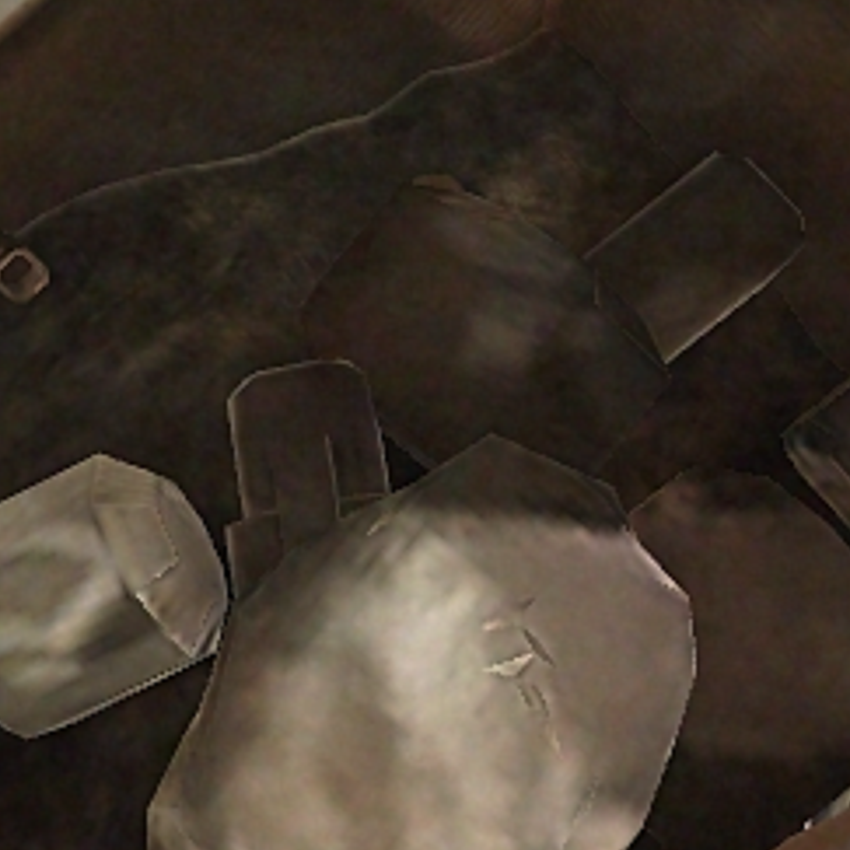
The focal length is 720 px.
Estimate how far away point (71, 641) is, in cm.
8.3
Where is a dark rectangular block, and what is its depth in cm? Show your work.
Location: (718, 225)
Opposite edges: (659, 195), (743, 300)
Size in pixels = sqrt((743 - 659)**2 + (300 - 195)**2) = 134 px
Actual size ~ 3.1 cm
Distance from the camera = focal length * actual size / size in pixels = 720 * 3.1 / 134 = 16.7 cm
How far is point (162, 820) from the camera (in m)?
0.094
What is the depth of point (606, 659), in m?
0.093
